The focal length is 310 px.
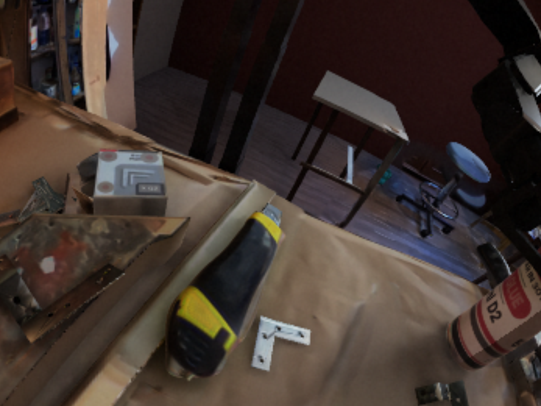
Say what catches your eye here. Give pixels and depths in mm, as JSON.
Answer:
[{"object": "mottled triangular box", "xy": [56, 253], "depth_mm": 143}, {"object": "white glue bottle", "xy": [516, 308], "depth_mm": 185}, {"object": "grey clamp", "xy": [529, 377], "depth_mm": 221}]

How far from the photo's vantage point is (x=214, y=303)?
0.578 ft

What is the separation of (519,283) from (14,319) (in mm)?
340

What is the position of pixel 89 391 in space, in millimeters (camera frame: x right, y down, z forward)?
(-97, 102, 125)

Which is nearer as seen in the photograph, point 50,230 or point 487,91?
point 50,230

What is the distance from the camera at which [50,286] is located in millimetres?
130

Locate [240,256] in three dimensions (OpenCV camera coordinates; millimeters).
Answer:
(-21, 39, 218)

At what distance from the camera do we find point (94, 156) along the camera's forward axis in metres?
0.23

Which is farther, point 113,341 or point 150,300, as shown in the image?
point 150,300

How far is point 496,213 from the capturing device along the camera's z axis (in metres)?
0.20

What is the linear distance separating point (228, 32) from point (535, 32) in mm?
633

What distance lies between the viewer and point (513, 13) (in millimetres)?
338

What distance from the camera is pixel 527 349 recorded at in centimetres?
23.0

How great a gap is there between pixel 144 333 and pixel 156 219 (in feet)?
0.24

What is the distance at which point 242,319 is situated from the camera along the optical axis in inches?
7.18

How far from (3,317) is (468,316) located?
34.5cm

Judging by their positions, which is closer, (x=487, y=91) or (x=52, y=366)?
(x=52, y=366)

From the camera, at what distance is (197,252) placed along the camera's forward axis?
221 mm
